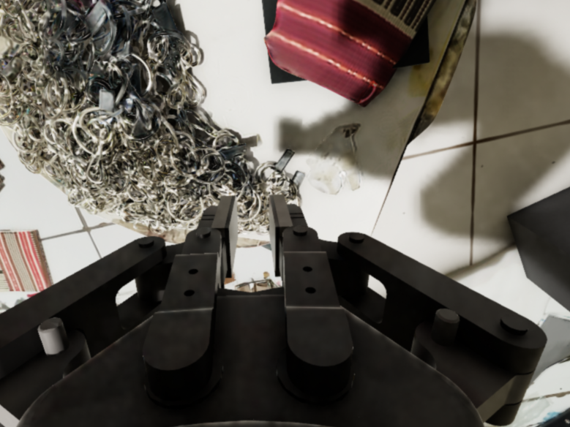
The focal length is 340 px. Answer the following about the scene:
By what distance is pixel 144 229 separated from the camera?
0.963 feet

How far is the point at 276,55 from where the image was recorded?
23.8cm

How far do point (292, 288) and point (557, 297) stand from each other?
654 mm

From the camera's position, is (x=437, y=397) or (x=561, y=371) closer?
(x=437, y=397)

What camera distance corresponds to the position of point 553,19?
1.524ft

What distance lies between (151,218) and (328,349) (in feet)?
0.819

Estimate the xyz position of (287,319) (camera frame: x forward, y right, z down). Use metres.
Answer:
(0.068, 0.000, 0.021)

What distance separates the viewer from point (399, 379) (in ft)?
0.219

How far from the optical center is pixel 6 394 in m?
0.066

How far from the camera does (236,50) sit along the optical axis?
0.248 m

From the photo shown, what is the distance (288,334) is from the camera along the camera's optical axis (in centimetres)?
6.5

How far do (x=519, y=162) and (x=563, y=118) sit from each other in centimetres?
8.0

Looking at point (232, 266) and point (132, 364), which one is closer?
point (132, 364)

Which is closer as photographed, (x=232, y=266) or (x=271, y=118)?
(x=232, y=266)

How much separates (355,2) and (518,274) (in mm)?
607

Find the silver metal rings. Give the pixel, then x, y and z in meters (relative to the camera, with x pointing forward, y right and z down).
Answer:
[99,140], at (0.215, -0.123, -0.048)

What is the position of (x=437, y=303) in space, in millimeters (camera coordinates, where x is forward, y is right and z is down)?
(87, 37, 22)

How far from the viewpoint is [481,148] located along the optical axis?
0.529 m
